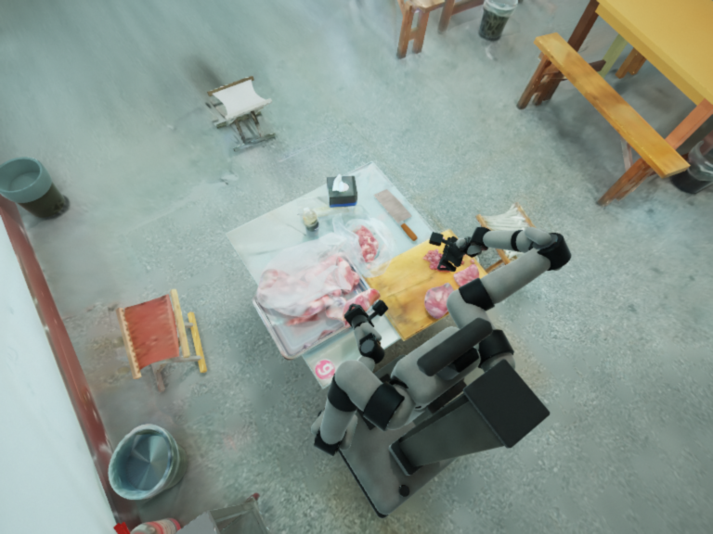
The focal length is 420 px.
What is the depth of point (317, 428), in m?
1.149
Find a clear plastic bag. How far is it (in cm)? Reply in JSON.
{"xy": [302, 269], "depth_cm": 164.6}
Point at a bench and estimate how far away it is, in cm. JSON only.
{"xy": [640, 137], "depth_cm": 227.6}
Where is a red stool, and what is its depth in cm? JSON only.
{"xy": [144, 322], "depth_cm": 178.8}
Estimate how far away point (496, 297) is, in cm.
106.8
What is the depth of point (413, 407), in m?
0.958
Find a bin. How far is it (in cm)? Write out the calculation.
Location: (154, 462)
Endpoints: (122, 439), (165, 489)
Span in pixels = sqrt((165 - 122)^2 + (489 - 439)^2) = 66 px
Physical span: about 24.9 cm
Distance from the camera = focal length * physical span / span in pixels = 420 * 24.9 / 66 = 158.5 cm
